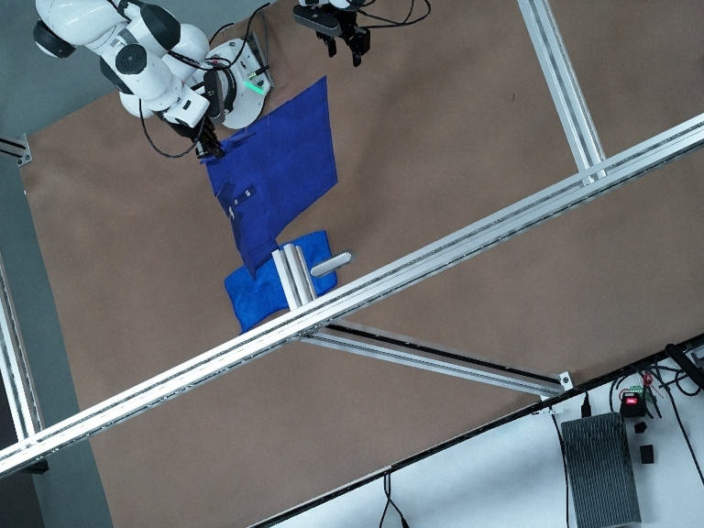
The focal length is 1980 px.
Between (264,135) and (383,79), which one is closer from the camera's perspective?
(264,135)

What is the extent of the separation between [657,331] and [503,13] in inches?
33.24

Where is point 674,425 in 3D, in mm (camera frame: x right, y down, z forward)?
(693, 348, 4282)

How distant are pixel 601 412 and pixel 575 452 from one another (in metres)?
0.115

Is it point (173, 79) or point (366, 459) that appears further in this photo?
point (366, 459)

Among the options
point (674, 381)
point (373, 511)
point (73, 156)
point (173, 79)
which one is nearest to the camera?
point (173, 79)

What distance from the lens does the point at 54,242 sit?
16.856 feet

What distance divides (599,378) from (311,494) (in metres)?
0.762

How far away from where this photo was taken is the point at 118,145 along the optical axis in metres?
5.082

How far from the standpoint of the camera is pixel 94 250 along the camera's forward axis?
507.2cm

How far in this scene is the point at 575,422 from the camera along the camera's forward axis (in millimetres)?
4330

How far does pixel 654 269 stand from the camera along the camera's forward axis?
4.343m

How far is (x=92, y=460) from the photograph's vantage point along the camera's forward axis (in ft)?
19.321

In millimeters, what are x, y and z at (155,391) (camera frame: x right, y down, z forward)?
(-349, 227, 3516)

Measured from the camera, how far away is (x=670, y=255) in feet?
14.207

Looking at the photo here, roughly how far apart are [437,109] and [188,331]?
0.840 meters

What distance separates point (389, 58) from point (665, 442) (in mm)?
1147

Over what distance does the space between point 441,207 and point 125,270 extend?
2.929ft

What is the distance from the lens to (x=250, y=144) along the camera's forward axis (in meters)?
4.347

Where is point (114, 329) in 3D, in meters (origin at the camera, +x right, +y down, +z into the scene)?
(-0.602, 0.166, 5.007)

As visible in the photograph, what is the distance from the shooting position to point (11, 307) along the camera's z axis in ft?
12.250

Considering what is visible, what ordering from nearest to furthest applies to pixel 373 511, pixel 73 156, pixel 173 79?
1. pixel 173 79
2. pixel 373 511
3. pixel 73 156

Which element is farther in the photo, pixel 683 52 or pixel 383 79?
pixel 383 79
